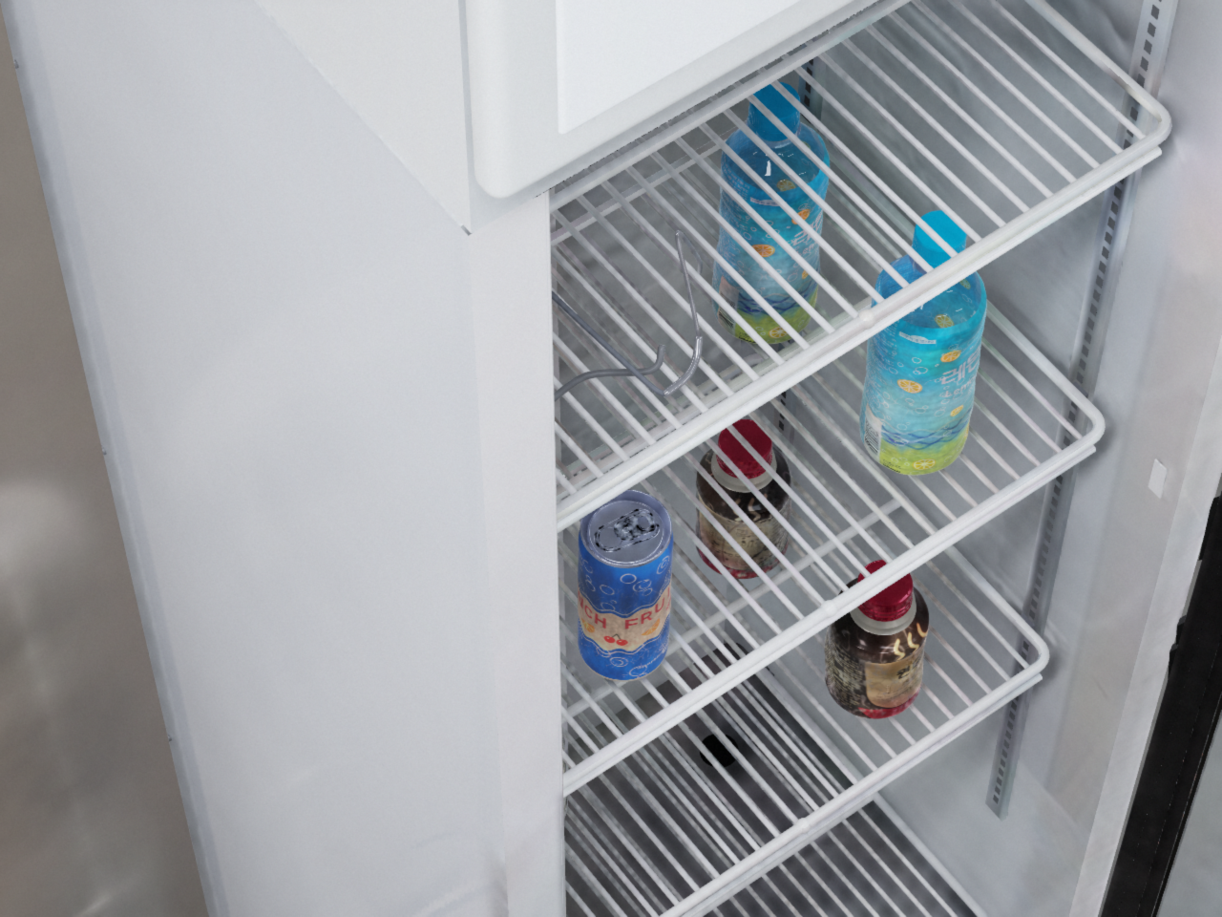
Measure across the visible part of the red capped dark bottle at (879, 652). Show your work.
True span ≈ 6.7 cm
Edges: (824, 652), (923, 652)
Span in the image = 923 - 824 = 99 px
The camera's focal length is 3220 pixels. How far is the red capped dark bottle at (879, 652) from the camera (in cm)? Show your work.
Distance = focal length * true span / span in the image = 3220 * 6.7 / 99 = 217.9 cm
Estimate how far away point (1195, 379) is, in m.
1.908
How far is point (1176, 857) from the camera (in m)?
2.313
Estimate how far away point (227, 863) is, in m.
2.420
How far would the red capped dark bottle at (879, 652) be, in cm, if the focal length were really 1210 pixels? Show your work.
Distance = focal length * true span / span in the image = 1210 * 6.7 / 99 = 81.9 cm
